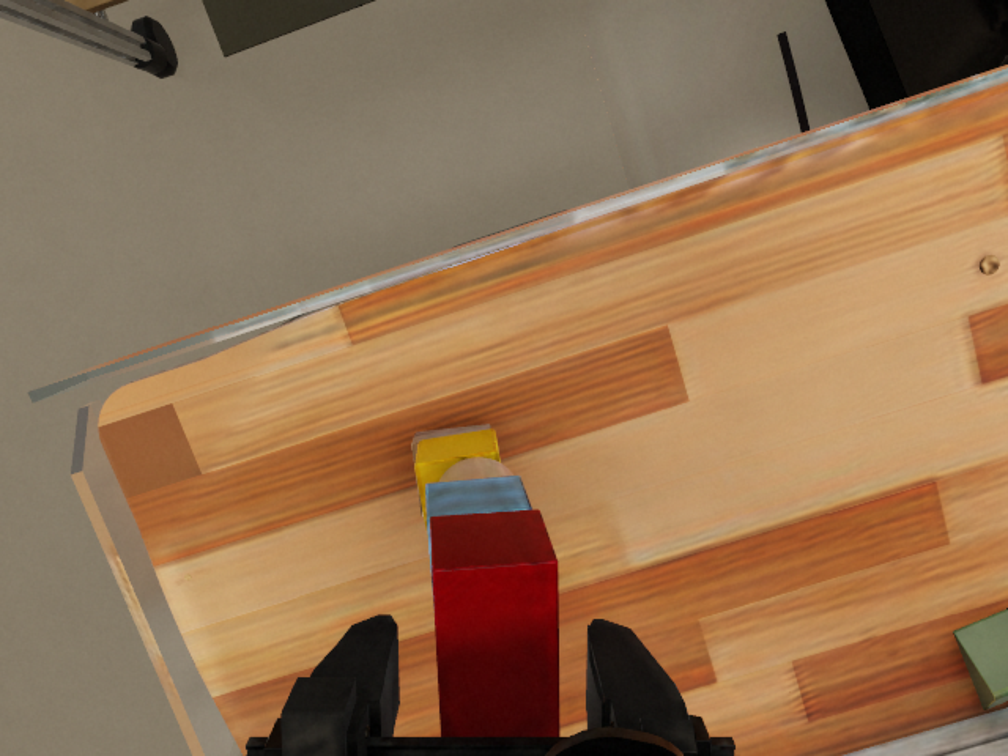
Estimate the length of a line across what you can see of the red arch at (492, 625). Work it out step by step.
Physical size ≈ 2.9 cm
Endpoints: (435, 628), (558, 622)
Size in the image = √((558 − 435)² + (628 − 622)²) = 123 px
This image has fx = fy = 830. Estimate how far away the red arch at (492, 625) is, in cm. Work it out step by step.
Depth = focal length × physical size / size in the image = 830 × 2.9 / 123 = 19.6 cm
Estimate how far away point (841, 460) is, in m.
0.327
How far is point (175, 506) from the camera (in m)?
0.330
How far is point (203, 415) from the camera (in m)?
0.322
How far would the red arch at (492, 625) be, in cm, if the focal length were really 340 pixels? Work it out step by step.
Depth = focal length × physical size / size in the image = 340 × 2.9 / 123 = 8.0 cm
